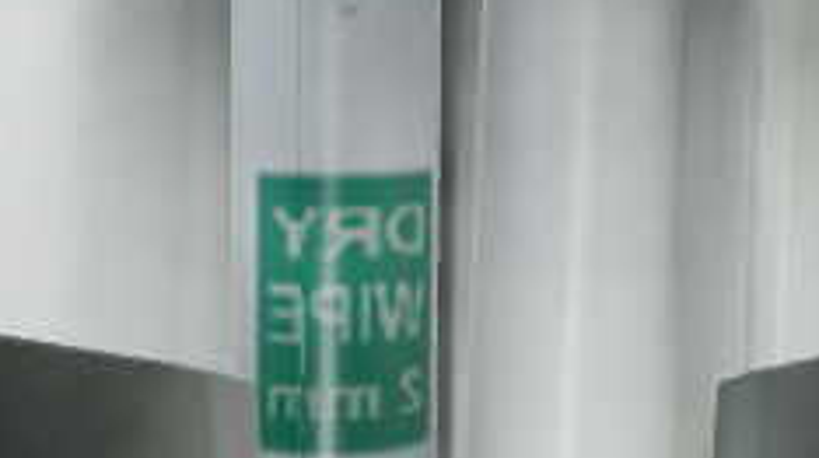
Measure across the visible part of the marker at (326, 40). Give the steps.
Real size ≈ 1.7 cm
Opposite edges: (231, 40), (440, 40)
Apparent size = 440 - 231 = 209 px
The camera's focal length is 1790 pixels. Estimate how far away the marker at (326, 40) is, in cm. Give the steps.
Depth = focal length · real size / apparent size = 1790 · 1.7 / 209 = 14.6 cm
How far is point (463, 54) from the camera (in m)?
0.166
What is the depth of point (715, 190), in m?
0.160
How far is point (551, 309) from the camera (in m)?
0.152
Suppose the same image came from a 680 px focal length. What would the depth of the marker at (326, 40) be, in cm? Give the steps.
Depth = focal length · real size / apparent size = 680 · 1.7 / 209 = 5.5 cm
